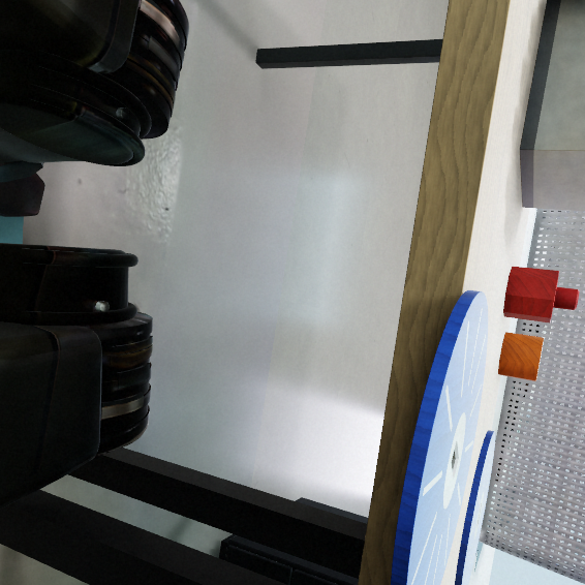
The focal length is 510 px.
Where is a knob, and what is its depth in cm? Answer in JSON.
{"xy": [537, 287], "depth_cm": 28.6}
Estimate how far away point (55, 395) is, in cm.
27.0
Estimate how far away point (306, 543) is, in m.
0.374
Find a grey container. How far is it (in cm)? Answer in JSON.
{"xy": [539, 522], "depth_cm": 42.4}
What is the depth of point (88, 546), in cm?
30.7
